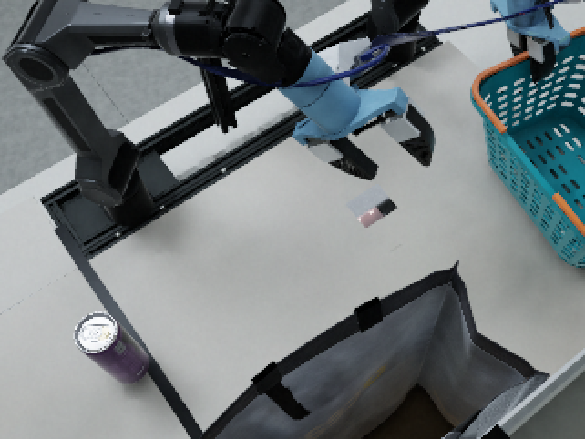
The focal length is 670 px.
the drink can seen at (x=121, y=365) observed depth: 0.923m
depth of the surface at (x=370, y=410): 0.860m
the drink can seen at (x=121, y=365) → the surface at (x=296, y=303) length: 0.269m
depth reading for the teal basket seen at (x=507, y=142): 0.948m
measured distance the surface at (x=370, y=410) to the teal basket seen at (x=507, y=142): 0.426m
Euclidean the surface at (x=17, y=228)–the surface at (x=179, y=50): 0.575m
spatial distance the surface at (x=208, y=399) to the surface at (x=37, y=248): 0.385m
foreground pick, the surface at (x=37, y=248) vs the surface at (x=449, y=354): The surface at (x=449, y=354)
